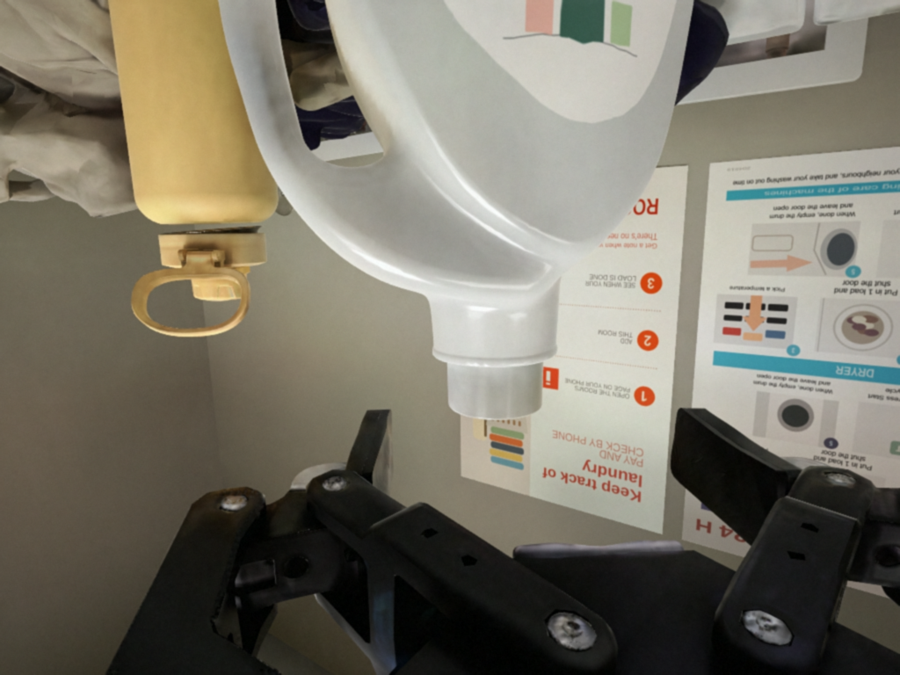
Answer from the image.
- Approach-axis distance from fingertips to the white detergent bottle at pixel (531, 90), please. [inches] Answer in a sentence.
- Looking down the gripper's axis, the fingertips are behind the white detergent bottle at pixel (531, 90) by 1.9 inches.
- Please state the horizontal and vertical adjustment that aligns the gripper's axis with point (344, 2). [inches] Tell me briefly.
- Move the gripper 2.3 inches left and 5.2 inches up.
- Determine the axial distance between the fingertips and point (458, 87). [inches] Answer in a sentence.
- Depth-wise, along the approach, point (458, 87) lies in front of the fingers by 1.7 inches.
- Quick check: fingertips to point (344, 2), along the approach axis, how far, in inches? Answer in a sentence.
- For the fingertips to be even with point (344, 2), the arm must advance 2.2 inches.
